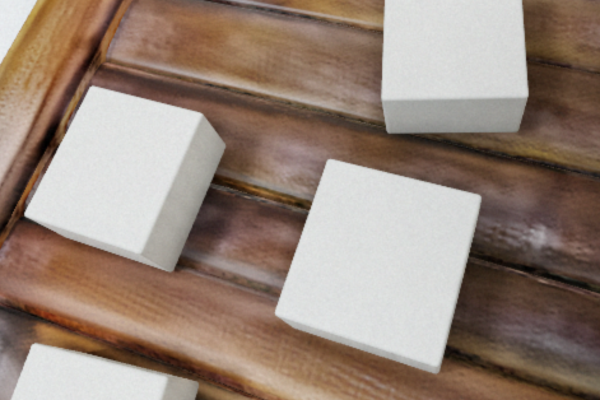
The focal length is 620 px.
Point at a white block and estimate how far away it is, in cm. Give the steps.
Location: (460, 36)
Edge pixels: (383, 53), (526, 51)
Span in the image = √((526 − 383)² + (53 − 51)²) = 143 px
True span ≈ 4.4 cm
Depth = focal length × true span / span in the image = 620 × 4.4 / 143 = 19.1 cm
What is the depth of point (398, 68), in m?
0.196
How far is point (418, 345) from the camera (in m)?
0.163
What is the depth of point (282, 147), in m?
0.222
